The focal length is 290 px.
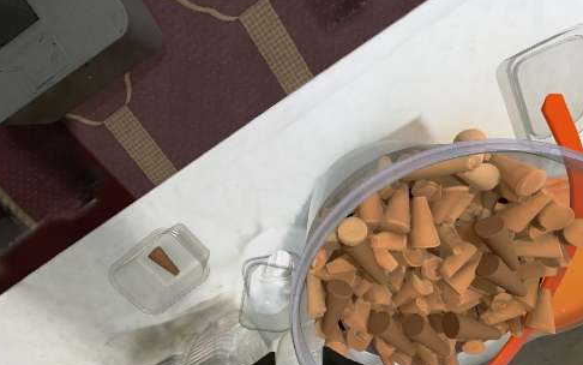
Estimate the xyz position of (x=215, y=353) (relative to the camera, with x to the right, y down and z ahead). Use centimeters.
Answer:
(-7.9, 18.3, 29.4)

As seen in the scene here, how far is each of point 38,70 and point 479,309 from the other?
1.00 metres

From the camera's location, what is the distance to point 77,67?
73.4 centimetres

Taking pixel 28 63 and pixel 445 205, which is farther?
pixel 28 63

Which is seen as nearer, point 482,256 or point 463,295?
point 482,256

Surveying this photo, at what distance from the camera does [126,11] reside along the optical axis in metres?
0.71

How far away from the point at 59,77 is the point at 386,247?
2.949ft

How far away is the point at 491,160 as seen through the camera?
0.582ft

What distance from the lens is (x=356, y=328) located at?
7.90 inches

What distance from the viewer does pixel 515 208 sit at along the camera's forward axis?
170mm

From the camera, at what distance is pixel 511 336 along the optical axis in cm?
21.3

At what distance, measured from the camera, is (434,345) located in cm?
18.3

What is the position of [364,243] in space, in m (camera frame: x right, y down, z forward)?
(0.044, 0.036, 0.165)

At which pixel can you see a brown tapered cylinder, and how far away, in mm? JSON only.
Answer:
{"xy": [335, 307], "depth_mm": 176}

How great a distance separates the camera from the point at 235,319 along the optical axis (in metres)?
0.34

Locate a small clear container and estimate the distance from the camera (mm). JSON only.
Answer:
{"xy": [154, 280], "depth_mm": 348}

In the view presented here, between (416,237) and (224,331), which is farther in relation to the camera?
(224,331)

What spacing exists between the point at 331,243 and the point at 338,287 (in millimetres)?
31

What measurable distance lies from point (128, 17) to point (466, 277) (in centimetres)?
85.6
